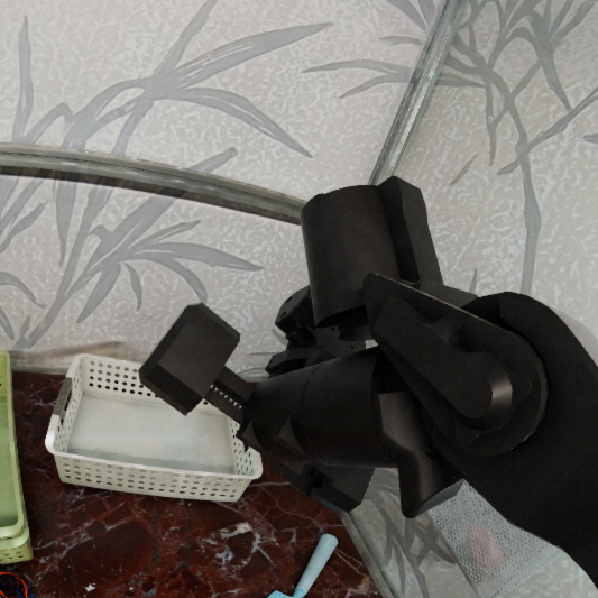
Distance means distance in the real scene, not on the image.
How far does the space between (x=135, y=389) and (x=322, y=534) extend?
39.5 cm

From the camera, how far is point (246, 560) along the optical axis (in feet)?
1.304

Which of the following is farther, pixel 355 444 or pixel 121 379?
pixel 121 379

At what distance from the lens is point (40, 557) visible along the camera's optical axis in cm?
27.6

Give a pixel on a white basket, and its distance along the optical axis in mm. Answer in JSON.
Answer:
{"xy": [110, 456], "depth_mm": 455}

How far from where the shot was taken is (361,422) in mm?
134

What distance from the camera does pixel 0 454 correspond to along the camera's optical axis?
336mm

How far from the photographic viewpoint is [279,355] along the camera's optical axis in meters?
0.229

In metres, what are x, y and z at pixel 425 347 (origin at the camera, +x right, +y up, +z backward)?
(0.036, -0.013, -0.098)

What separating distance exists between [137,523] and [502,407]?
48.5cm

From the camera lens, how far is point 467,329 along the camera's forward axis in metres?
0.094

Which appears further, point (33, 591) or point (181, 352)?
point (33, 591)

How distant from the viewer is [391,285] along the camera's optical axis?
118mm

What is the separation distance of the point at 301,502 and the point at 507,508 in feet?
1.721

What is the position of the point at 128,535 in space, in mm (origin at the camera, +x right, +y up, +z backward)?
(-220, -301, -361)

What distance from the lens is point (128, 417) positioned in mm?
535

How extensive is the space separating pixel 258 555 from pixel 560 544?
0.464 m

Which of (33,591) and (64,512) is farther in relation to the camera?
(64,512)
